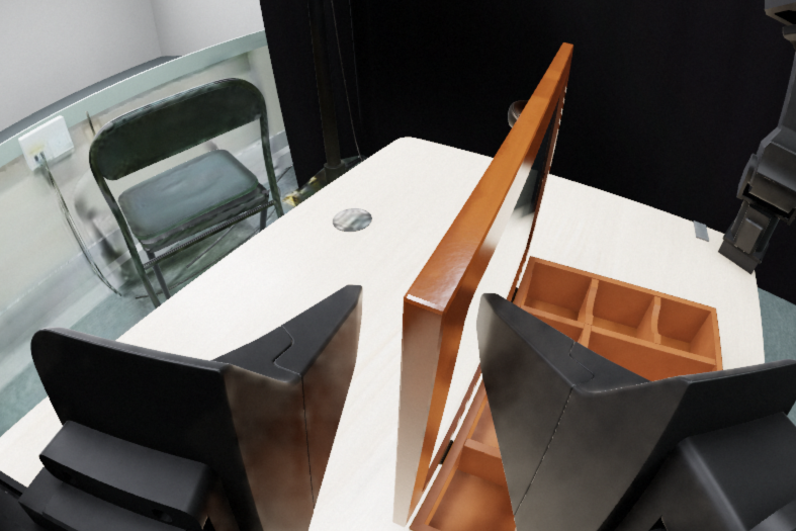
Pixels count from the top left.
**The point at (697, 319) is on the left or the right of the end effector?**
Confirmed: right.

**Move the jaws to point at the point at (395, 494): how far each way? (Unit: centimeters)**
Roughly 0.5 centimeters left and 9.5 centimeters down.

**Should the jaws be shifted right to match up with the point at (558, 292)? True or false?**
true

**How should the TCP move vertically in its camera image, up or down, to point straight at the point at (697, 319)?**
That's a move down.

